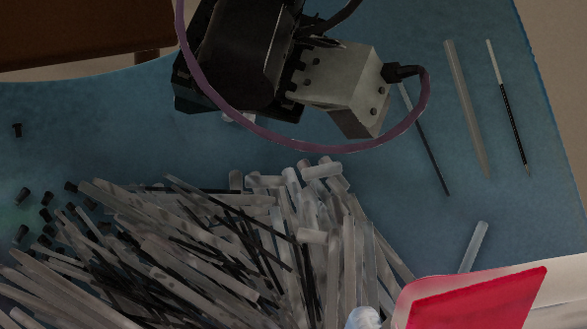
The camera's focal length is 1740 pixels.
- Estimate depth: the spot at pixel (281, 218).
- 4 ft
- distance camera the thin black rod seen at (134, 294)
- 4 ft
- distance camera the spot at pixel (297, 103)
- 4 ft
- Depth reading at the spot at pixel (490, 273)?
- 4 ft
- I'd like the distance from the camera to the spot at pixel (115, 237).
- 4 ft
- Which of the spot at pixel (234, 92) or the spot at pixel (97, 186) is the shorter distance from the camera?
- the spot at pixel (234, 92)
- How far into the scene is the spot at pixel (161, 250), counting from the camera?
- 4 ft
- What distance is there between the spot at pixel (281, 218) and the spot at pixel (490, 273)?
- 1 ft
